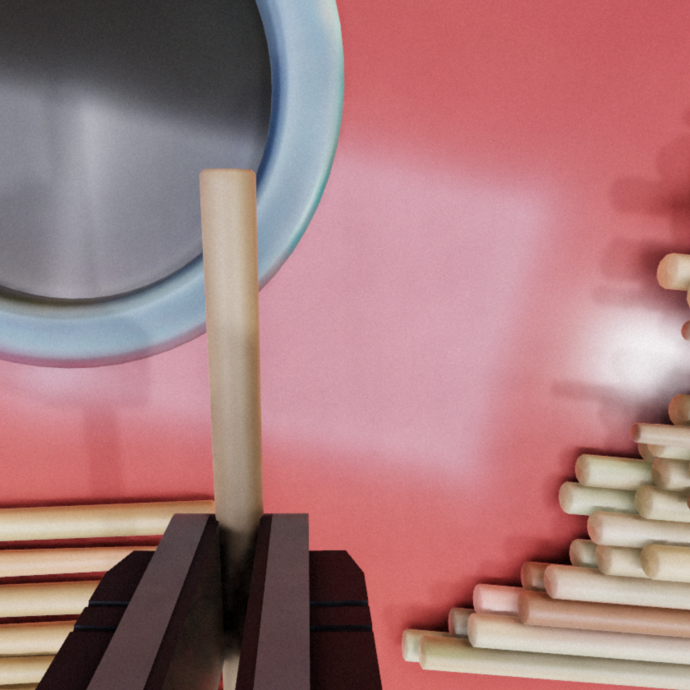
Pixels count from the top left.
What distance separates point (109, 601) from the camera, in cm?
6.7 centimetres
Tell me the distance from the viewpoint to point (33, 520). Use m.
0.134 metres
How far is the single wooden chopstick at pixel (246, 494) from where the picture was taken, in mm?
76 millimetres
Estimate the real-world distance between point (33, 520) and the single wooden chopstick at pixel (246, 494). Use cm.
8.7 centimetres
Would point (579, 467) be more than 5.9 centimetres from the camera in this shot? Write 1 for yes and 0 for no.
1
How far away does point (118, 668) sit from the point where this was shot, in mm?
53 millimetres
